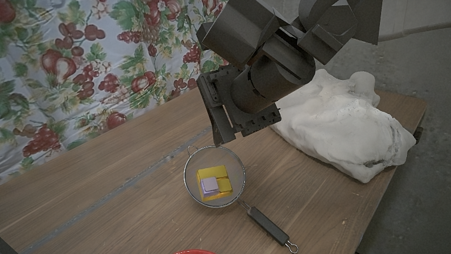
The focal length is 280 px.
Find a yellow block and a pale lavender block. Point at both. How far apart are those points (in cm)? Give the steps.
Yellow block: pixel (207, 173), depth ≈ 57.8 cm
Pale lavender block: pixel (211, 183), depth ≈ 54.4 cm
Difference in the image plane ≈ 1.6 cm
Depth difference = 57.8 - 54.4 = 3.4 cm
Straight-line distance = √(difference in the image plane² + depth difference²) = √(1.6² + 3.4²) = 3.8 cm
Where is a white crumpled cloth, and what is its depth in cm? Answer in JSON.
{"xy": [330, 103], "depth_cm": 72.9}
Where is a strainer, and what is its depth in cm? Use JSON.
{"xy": [195, 161], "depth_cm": 59.9}
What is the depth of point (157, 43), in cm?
92.8
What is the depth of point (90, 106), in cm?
81.8
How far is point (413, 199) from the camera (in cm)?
106.9
